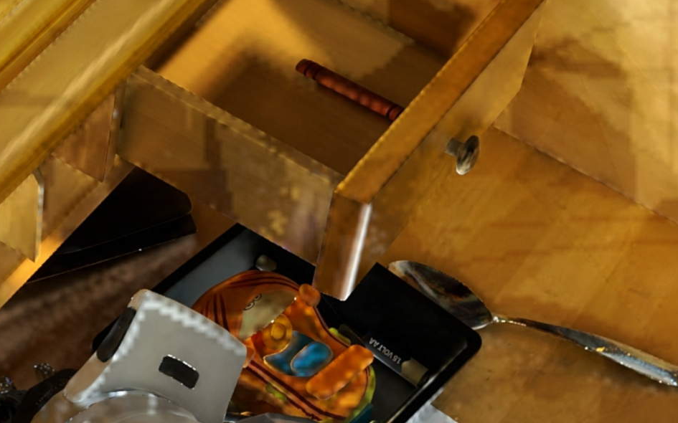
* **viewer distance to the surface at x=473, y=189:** 1.5 metres.
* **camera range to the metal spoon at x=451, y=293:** 1.4 metres.
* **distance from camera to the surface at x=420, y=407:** 1.3 metres.
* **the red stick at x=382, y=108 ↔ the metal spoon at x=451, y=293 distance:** 0.2 metres.
